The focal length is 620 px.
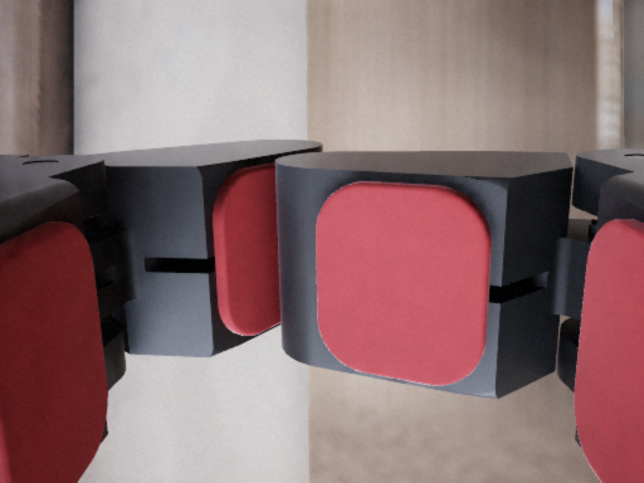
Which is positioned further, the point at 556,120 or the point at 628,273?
the point at 556,120

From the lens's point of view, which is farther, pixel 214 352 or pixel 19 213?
pixel 214 352

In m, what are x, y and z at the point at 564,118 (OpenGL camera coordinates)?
(0.069, 0.035, -0.178)

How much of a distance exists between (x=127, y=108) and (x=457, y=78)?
0.150 meters

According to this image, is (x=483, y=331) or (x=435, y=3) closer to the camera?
(x=483, y=331)

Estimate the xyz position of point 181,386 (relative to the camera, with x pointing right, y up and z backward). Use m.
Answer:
(-0.059, -0.061, -0.260)

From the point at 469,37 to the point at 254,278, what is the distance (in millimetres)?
110

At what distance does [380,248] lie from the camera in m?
0.104

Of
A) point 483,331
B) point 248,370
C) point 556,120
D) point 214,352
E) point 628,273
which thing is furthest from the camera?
point 248,370

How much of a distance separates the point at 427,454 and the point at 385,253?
0.369 ft

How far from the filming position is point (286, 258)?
117 mm

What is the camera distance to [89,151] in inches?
10.98

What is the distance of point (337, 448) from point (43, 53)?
0.666 feet

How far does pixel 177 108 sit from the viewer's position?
0.261 m

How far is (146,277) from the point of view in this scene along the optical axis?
4.72 inches

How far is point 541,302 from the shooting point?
0.352ft

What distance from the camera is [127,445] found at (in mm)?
271

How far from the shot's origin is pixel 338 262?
0.108m

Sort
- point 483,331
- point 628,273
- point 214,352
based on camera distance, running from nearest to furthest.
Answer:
point 628,273 < point 483,331 < point 214,352

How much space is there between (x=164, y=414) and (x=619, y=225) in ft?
0.748

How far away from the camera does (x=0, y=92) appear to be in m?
0.251

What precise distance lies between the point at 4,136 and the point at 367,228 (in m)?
0.205

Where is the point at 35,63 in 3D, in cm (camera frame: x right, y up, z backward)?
(-12.1, 7.5, -26.3)
